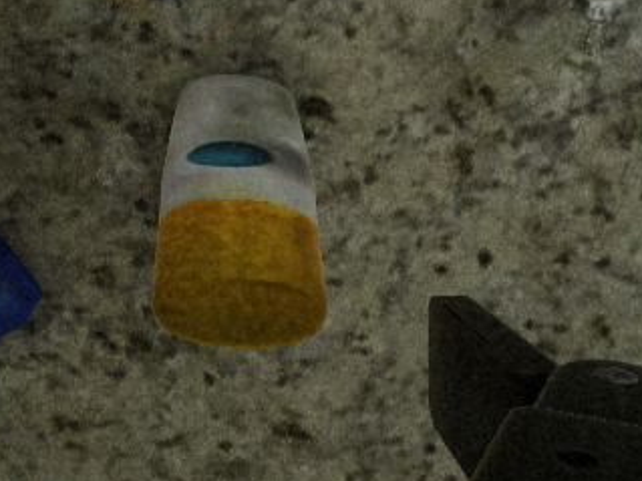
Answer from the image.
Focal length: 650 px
| camera distance difference pixel (168, 272) vs pixel (586, 365) (centimeters) | 5 |
| depth of the white bottle at (202, 162) (centimeters) | 16 |
| pixel (608, 347) distance to camera (centimeters) | 30 |
